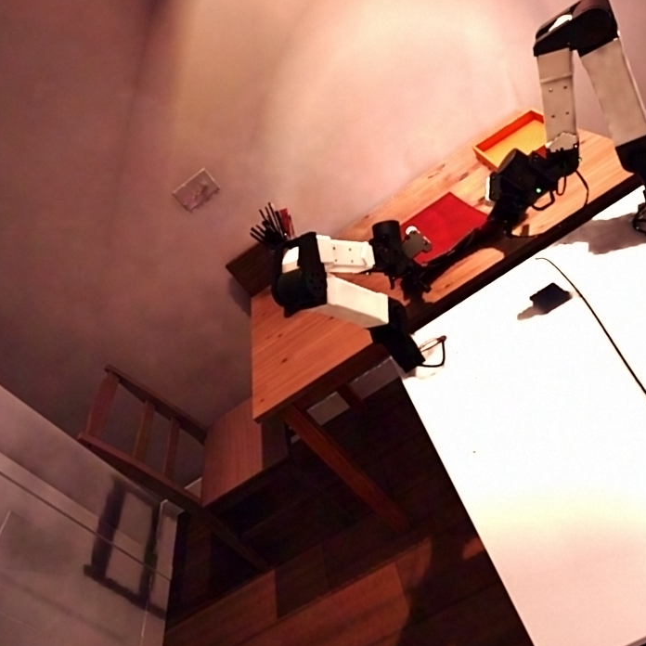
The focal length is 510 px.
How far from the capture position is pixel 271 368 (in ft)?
4.939

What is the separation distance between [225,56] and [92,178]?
1.991ft

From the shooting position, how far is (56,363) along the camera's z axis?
203.7 cm

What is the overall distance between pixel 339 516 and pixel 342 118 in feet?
4.673

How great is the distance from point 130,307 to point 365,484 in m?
1.120

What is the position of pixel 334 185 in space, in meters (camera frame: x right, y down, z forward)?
(0.040, -0.505, 1.859)

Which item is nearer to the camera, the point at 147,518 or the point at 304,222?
the point at 304,222

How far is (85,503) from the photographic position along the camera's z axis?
2082 millimetres

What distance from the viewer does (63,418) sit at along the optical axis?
2.171m

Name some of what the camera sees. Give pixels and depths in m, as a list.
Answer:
- chair [228, 445]: 1.900 m

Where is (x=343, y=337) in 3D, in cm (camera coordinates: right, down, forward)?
(5.6, 3.9, 139.6)

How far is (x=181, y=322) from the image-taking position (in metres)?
2.034

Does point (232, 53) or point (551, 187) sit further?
point (232, 53)

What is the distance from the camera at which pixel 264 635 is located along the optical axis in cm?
175.7

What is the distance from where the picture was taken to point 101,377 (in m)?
2.101

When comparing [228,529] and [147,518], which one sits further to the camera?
[147,518]

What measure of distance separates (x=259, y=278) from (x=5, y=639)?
1402 mm

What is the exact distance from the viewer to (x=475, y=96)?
5.859 feet
